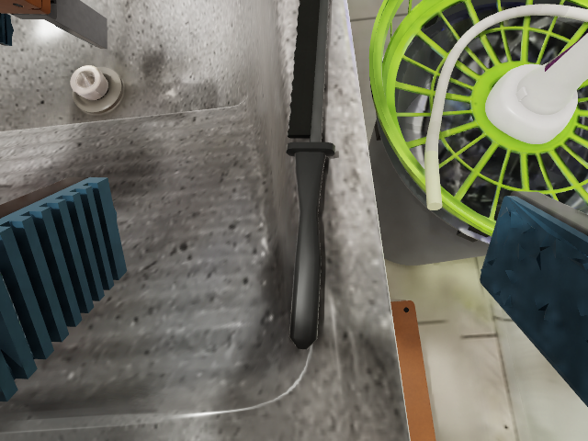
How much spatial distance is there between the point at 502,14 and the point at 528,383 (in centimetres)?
90.5

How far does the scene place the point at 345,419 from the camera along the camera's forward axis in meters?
0.128

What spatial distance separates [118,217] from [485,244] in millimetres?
482

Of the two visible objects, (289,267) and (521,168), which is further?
(521,168)

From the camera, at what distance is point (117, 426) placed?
0.133 meters

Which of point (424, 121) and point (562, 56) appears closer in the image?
point (562, 56)

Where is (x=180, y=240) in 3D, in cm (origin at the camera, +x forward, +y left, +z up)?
(18.9, 6.5, -1.1)

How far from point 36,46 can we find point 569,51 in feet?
1.925

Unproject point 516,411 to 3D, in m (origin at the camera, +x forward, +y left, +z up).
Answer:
(0.918, -0.623, -0.533)

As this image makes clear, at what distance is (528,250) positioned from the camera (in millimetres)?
63

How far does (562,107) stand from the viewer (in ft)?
1.325

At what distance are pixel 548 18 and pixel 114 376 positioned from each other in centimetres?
71.6

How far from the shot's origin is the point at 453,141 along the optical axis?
62.0 cm

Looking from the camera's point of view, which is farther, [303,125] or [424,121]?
[424,121]

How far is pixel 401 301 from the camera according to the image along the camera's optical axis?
759mm

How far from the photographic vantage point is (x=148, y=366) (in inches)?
5.73

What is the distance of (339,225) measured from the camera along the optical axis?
0.145 meters
